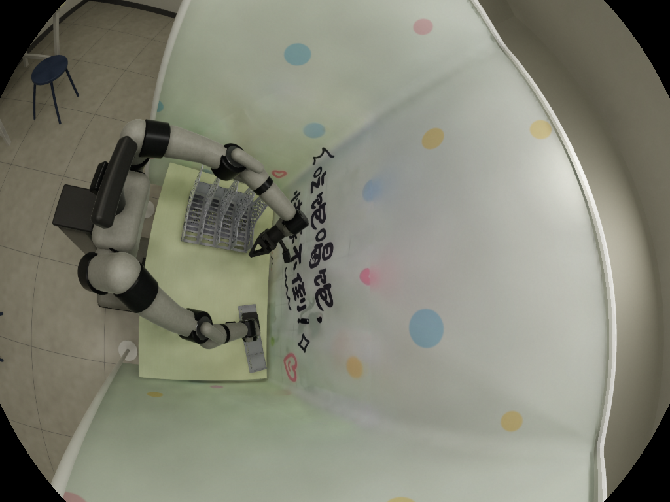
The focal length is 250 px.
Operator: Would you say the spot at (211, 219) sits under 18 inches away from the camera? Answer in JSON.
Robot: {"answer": false}
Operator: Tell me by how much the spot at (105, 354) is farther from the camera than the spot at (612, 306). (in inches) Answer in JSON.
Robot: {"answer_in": 32.6}
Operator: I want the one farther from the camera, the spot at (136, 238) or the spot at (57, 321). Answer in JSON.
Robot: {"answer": "spot at (57, 321)"}
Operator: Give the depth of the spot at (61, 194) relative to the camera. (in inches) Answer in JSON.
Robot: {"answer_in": 13.9}
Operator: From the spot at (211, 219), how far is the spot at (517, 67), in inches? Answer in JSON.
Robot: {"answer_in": 50.1}
